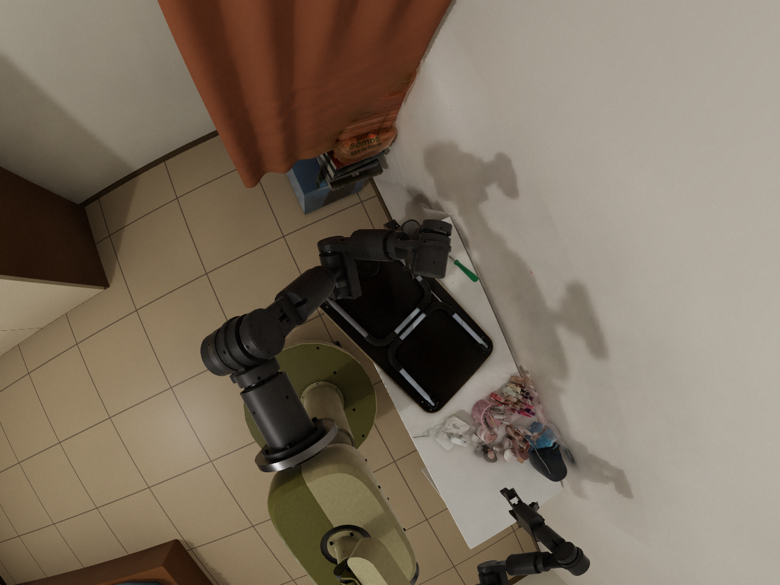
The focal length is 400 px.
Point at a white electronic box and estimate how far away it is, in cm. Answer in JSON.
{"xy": [455, 428], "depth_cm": 131.3}
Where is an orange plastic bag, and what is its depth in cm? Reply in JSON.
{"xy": [353, 146], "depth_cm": 140.8}
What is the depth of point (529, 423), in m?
1.405
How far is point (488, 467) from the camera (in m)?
1.367
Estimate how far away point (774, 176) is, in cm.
33.8
